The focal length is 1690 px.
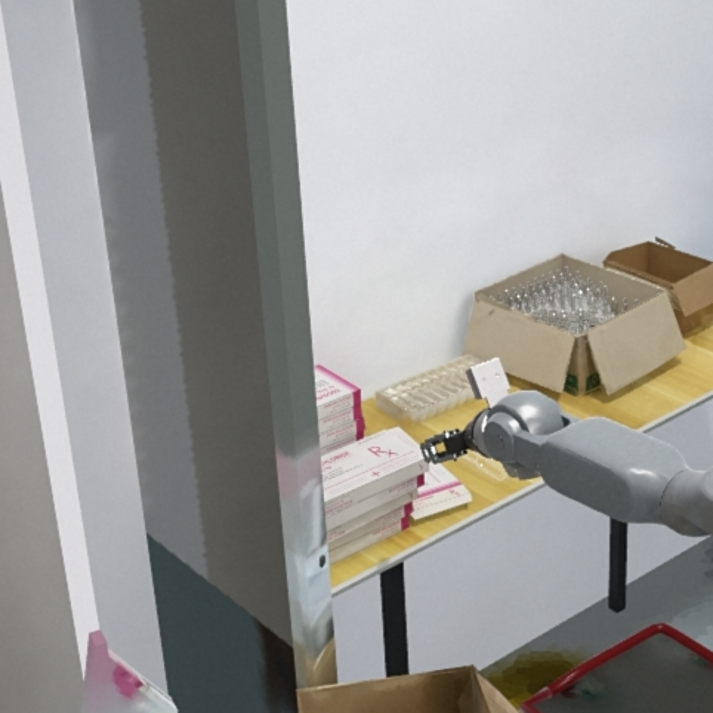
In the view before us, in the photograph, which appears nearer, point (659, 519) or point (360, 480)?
point (659, 519)

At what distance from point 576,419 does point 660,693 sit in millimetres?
1042

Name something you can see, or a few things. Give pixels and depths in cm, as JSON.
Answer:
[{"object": "stacked medication box", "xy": [361, 519], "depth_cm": 243.4}, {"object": "plastic vial tray", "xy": [422, 398], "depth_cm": 281.7}]

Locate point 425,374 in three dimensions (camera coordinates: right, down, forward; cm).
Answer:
(11.8, 3.2, 288.5)

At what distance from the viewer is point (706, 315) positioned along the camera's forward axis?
3055mm

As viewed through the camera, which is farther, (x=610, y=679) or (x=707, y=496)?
(x=610, y=679)

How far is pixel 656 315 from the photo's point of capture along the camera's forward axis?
2.876 metres

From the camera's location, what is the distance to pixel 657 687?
115.43 inches

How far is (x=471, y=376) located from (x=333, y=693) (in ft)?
1.601

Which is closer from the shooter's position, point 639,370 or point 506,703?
point 506,703

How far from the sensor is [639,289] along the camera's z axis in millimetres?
2951

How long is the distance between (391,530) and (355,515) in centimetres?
10.2

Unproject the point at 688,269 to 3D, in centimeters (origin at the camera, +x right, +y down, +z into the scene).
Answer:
(60.6, -15.8, 307.7)

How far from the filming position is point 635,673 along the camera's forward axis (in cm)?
296.8

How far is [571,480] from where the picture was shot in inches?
77.03

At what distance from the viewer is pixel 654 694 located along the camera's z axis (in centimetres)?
291.5

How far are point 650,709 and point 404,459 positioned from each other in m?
0.758

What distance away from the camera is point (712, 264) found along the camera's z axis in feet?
9.897
